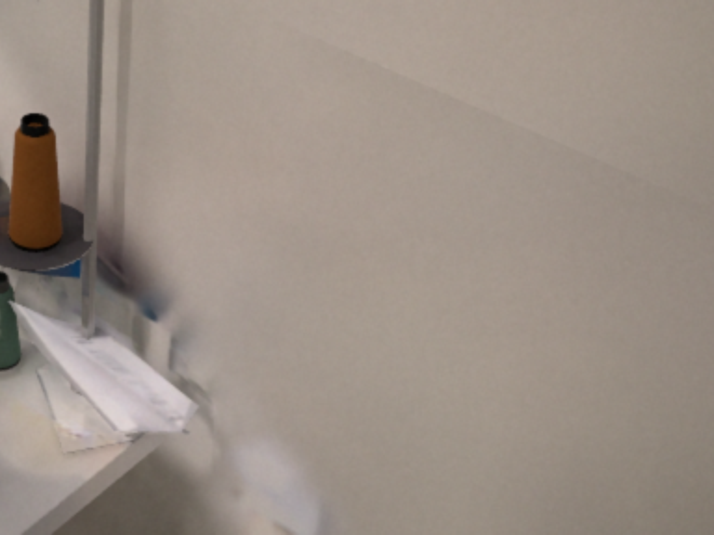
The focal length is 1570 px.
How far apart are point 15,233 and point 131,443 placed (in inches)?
10.95

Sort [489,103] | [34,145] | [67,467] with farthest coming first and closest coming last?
[67,467] > [34,145] > [489,103]

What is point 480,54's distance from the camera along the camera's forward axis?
133.3 centimetres

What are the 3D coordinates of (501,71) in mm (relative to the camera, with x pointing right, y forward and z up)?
(122, 1329, 166)

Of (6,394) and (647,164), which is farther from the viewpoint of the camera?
(6,394)

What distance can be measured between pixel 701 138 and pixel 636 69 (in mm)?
75

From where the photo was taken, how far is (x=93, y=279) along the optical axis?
1.71 m

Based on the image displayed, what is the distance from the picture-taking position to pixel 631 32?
4.081 ft

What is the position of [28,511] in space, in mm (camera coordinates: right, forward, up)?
(-347, 1646, -259)

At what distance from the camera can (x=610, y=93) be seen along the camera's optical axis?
1.28 m

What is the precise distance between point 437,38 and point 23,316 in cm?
65.9

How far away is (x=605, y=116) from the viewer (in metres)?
1.29

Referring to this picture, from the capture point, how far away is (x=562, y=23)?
4.182 ft

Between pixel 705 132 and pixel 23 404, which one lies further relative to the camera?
pixel 23 404

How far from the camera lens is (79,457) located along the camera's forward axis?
1719 millimetres

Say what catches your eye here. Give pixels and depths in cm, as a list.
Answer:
- green thread cone (6,340): 179.3 cm
- white paper packet (79,424): 175.8 cm
- orange thread cone (43,186): 160.7 cm

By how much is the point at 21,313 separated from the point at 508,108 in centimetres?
68.7

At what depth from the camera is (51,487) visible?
5.506 feet
